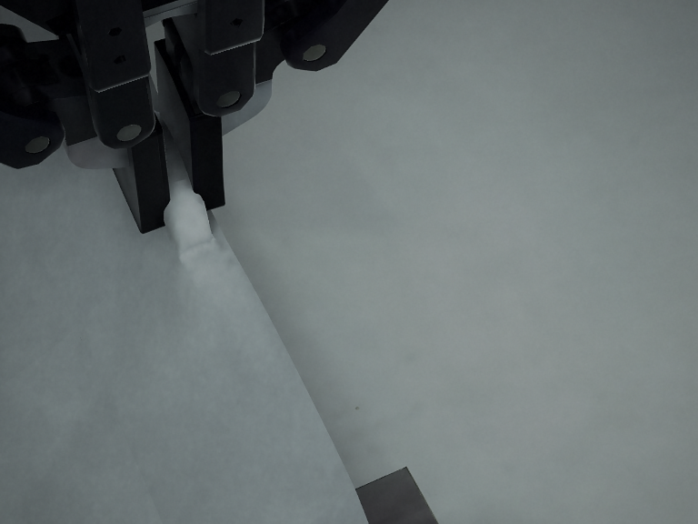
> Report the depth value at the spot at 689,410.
0.604 meters
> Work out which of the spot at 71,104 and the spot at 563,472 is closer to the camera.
the spot at 71,104
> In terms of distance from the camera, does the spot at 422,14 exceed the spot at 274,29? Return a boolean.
true
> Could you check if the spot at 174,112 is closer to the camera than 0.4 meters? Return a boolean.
false
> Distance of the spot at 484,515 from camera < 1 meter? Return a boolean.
true
